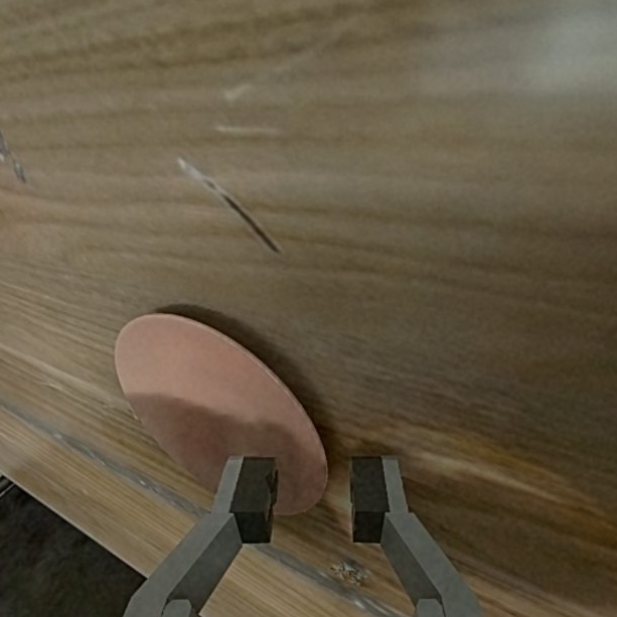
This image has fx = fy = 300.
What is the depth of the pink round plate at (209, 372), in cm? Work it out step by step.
Real size ≈ 9.7 cm
Edges: (129, 322), (314, 506)
Size in the image = √((314 - 129)² + (506 - 322)²) = 261 px
Depth = focal length × real size / size in the image = 300 × 9.7 / 261 = 11.1 cm
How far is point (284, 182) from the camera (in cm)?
7.4
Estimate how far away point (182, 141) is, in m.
0.08
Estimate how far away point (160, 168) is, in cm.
8.7
